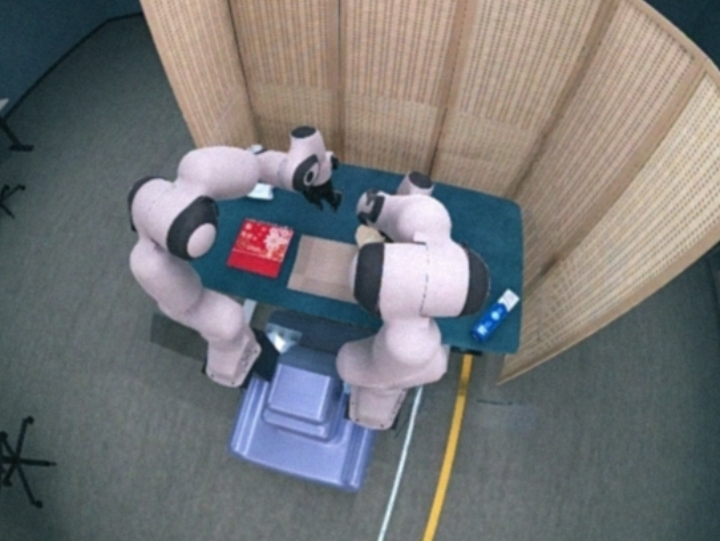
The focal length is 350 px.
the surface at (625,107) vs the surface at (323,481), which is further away the surface at (323,481)
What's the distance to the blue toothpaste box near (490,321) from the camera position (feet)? roughly 3.8 feet
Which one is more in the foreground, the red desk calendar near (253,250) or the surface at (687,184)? the surface at (687,184)
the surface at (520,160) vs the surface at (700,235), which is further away the surface at (520,160)
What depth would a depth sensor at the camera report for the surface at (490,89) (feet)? roughly 4.3 feet
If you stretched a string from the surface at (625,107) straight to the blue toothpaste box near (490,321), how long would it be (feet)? roughly 3.1 feet
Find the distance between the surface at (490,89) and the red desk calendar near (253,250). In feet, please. roughly 3.9 feet
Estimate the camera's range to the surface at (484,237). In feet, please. roughly 4.5 feet
